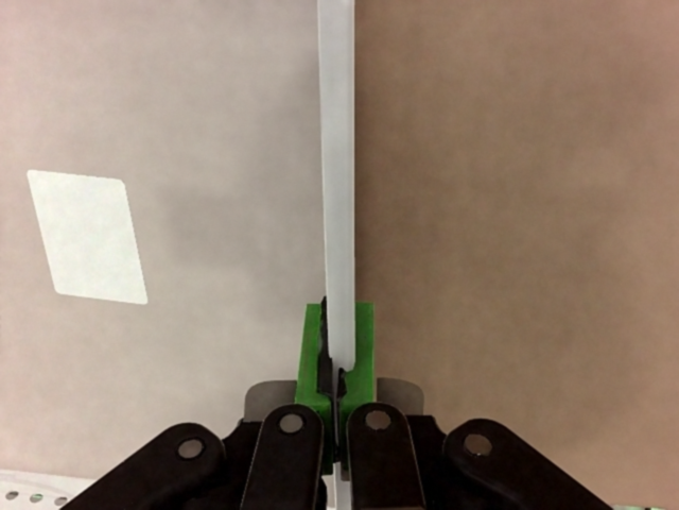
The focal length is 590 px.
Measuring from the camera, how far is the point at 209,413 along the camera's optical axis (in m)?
0.250

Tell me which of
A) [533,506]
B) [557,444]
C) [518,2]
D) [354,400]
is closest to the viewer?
[533,506]

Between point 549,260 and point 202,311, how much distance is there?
13.2cm

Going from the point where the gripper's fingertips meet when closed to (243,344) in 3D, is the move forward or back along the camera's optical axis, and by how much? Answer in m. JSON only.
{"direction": "forward", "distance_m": 0.069}

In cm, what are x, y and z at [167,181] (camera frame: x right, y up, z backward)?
(-5.7, 2.4, -19.6)

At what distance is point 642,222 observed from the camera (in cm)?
21.1

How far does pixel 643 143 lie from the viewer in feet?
0.645

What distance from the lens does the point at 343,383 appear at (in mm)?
125

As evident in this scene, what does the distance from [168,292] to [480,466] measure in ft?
0.481

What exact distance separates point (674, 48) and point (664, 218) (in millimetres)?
59

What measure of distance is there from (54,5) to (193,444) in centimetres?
13.5

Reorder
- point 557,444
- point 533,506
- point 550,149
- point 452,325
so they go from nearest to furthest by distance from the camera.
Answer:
point 533,506
point 550,149
point 452,325
point 557,444

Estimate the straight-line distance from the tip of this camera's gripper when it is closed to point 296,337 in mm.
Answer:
67

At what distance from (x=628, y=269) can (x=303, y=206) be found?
0.124 meters

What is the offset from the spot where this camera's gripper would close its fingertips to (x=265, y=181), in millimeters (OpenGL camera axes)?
(-24, 45, -32)

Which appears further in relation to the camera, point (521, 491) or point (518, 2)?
point (518, 2)

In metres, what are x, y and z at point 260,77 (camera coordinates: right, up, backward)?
(-0.023, 0.052, -0.174)

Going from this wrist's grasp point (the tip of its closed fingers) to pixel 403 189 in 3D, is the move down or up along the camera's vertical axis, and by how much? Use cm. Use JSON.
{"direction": "up", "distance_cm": 4.5}

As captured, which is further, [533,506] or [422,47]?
[422,47]

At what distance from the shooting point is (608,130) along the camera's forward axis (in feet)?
0.642

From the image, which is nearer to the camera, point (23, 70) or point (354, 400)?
point (354, 400)

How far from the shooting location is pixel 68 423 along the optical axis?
0.265 meters

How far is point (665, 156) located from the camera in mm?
198

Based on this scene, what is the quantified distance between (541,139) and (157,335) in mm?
159

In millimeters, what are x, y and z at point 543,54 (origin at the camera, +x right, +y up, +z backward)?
(64, 63, -186)

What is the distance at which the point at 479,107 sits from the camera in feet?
0.645

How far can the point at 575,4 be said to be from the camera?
177mm
